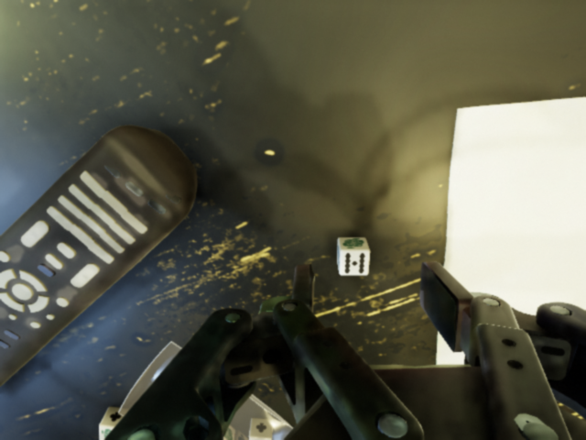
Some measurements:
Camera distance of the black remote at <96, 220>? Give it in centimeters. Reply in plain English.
It's 17.1 cm away.

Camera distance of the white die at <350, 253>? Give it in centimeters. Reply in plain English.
It's 19.3 cm away.

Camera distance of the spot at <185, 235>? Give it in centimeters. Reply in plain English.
It's 20.8 cm away.

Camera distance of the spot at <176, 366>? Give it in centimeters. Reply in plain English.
It's 9.3 cm away.

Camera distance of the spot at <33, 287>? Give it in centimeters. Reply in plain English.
It's 18.9 cm away.

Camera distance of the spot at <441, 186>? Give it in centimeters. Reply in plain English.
It's 19.5 cm away.

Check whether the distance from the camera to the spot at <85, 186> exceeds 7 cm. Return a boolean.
true

